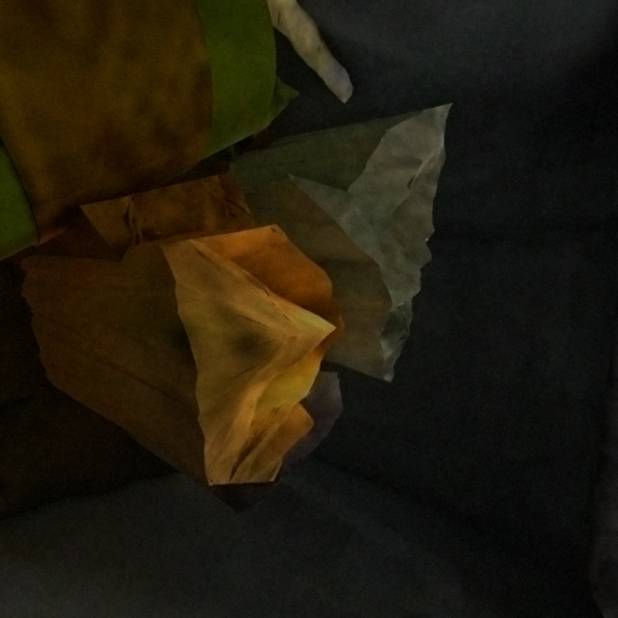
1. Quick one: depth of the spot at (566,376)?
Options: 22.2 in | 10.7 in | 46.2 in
10.7 in
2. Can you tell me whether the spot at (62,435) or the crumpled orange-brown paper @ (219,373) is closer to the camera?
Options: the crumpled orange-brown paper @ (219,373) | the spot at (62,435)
the crumpled orange-brown paper @ (219,373)
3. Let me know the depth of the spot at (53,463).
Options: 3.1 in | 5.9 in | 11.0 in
5.9 in
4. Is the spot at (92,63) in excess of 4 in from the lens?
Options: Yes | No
No
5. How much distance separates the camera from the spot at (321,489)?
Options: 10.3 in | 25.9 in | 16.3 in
10.3 in
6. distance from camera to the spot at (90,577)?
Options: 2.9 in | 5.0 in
5.0 in
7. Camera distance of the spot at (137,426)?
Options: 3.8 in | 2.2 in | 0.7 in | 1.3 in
3.8 in
